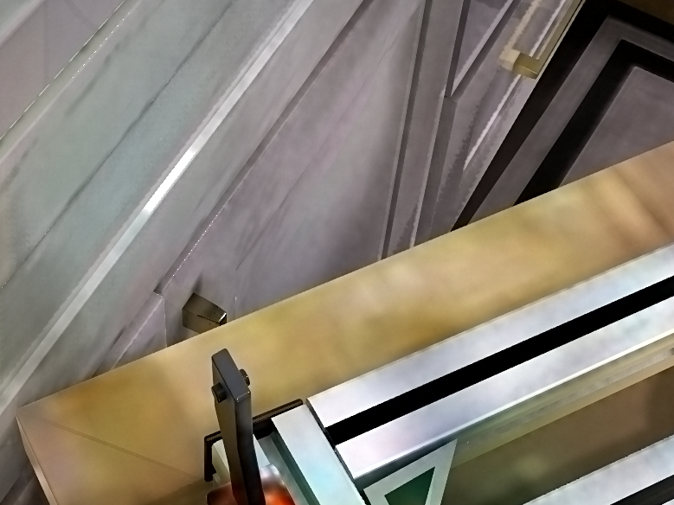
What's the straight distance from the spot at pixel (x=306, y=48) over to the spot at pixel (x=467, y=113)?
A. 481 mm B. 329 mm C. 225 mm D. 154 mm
A
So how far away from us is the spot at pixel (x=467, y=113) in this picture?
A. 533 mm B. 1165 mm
B
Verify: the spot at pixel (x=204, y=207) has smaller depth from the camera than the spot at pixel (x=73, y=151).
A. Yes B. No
B
